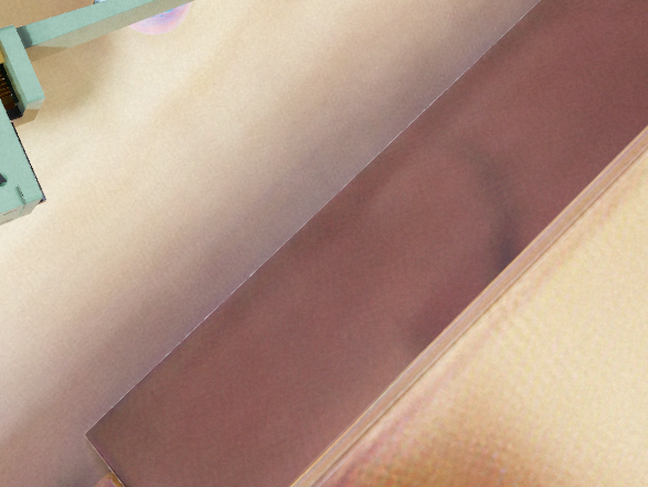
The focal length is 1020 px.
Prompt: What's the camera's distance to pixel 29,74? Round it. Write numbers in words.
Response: thirty-four centimetres

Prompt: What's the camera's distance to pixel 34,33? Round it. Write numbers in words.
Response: thirty-four centimetres

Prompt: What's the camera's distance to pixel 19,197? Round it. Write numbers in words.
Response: thirty-three centimetres

